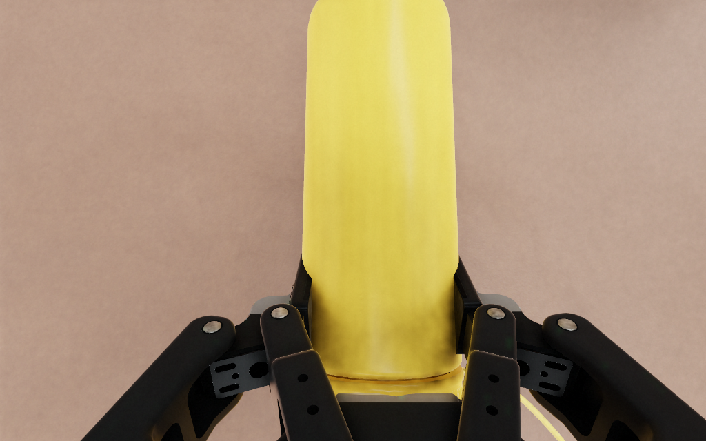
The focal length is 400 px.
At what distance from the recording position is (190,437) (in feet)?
0.330

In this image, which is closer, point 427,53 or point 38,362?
point 427,53

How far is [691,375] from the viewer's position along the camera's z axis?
222mm

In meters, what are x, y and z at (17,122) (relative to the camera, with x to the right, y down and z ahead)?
(-0.207, -0.060, 0.244)

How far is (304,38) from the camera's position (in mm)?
242

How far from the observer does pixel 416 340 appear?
12.5cm

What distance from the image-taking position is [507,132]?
0.769ft

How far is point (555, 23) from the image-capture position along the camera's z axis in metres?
0.238

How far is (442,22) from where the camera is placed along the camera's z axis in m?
0.152

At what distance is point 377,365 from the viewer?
0.122 metres

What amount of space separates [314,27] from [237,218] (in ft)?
0.401

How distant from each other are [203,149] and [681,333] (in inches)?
11.70

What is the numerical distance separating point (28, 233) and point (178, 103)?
0.120 meters

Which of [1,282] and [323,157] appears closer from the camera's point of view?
[323,157]

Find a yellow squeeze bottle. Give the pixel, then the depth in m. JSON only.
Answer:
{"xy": [405, 162], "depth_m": 0.133}

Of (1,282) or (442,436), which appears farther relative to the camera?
(1,282)

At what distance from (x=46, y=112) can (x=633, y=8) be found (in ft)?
1.189

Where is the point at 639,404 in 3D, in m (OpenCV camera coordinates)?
(0.064, 0.041, 0.088)
